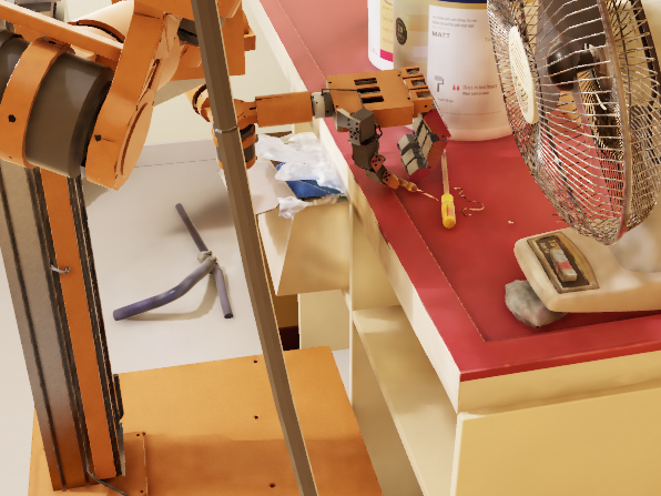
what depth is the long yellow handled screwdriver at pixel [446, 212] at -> Somewhere near 4.9 ft.
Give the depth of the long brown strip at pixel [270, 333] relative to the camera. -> Maybe 0.9 ft.
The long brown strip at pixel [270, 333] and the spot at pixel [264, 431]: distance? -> approx 5.2 ft
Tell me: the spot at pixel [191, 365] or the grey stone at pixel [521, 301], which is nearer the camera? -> Pretty sure it's the grey stone at pixel [521, 301].
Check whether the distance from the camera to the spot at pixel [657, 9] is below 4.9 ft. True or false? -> true
